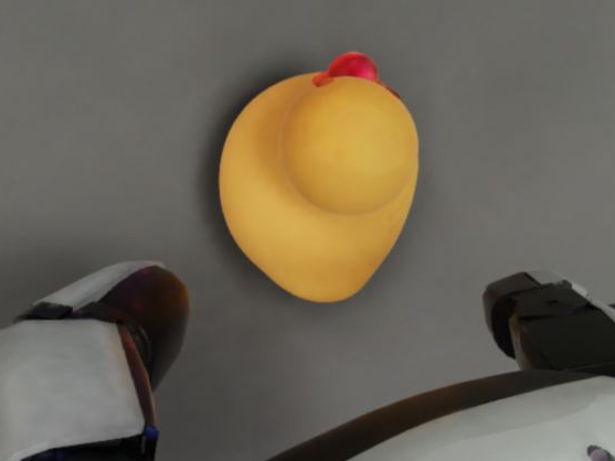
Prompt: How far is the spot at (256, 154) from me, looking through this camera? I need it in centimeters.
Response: 26.3 cm

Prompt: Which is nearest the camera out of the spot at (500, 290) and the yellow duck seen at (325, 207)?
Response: the spot at (500, 290)

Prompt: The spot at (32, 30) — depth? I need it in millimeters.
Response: 275 mm

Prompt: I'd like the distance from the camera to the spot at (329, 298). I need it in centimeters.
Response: 26.1 cm

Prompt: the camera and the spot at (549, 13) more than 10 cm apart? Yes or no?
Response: yes

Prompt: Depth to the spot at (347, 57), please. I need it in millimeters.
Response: 244 mm

